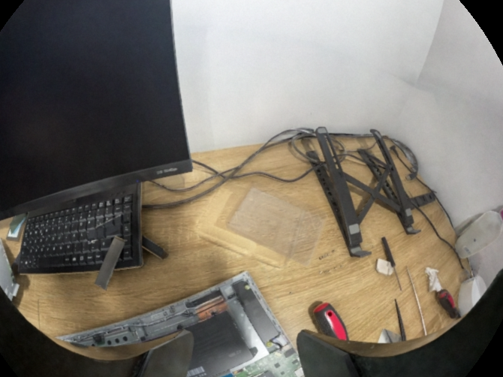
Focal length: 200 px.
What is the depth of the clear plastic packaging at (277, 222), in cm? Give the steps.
True size ≈ 14.6 cm
Edges: (235, 203), (320, 241)
Apparent size = √((320 - 235)² + (241 - 203)²) = 93 px
Depth = focal length · true size / apparent size = 200 · 14.6 / 93 = 31.4 cm
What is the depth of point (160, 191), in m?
0.337
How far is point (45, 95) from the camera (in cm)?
11.6
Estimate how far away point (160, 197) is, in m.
0.329
